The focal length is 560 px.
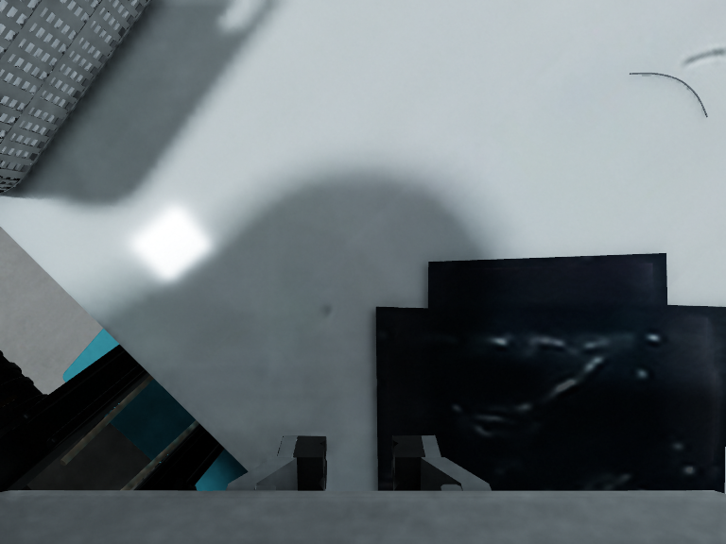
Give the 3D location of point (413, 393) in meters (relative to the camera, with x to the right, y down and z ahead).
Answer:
(0.022, 0.052, 0.239)

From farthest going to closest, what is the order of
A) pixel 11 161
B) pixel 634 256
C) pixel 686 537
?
1. pixel 634 256
2. pixel 11 161
3. pixel 686 537

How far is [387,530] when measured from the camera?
125 mm

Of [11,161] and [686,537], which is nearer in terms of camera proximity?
[686,537]

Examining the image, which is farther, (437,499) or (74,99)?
(74,99)

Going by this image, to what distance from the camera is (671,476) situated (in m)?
0.244

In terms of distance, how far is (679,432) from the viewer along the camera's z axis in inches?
9.58

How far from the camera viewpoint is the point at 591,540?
12.2cm

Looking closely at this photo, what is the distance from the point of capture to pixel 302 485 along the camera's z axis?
0.176 m

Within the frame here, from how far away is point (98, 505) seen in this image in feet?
0.440

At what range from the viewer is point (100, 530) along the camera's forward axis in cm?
12.5

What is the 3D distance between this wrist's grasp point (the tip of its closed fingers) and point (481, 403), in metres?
0.070

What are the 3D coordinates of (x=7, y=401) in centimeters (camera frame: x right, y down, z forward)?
(-25.3, 9.2, 40.0)

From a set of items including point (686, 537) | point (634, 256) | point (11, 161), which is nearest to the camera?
point (686, 537)

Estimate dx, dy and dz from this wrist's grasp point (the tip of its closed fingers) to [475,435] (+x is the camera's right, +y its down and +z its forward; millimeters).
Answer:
(49, 8, 47)

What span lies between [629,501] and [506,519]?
32 mm

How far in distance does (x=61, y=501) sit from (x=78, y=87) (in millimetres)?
158

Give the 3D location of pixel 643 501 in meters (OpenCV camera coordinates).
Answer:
(0.067, 0.055, 0.135)

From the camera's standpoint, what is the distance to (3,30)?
164mm

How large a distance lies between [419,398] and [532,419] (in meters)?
0.050

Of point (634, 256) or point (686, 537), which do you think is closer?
point (686, 537)

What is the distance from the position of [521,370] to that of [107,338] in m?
0.805

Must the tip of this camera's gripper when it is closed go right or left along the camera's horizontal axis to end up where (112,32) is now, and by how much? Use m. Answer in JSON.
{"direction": "left", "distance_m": 0.095}

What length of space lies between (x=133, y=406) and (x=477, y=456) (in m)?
0.788

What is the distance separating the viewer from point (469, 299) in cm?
23.8

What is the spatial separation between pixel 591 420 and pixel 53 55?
0.252 m

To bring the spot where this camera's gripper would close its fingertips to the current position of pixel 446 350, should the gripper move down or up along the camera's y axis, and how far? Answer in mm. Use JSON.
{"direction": "up", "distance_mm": 29}
